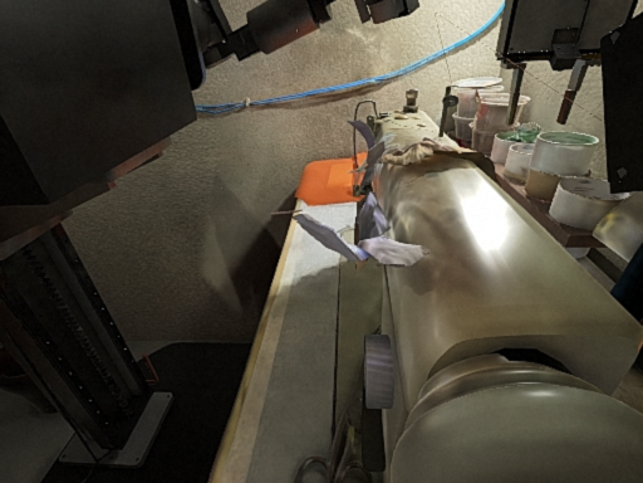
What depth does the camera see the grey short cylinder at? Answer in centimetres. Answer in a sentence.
It's 20.9 cm away.
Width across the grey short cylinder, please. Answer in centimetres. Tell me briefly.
Roughly 1.7 cm.
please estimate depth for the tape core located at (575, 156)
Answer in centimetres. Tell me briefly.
Around 48.9 cm.
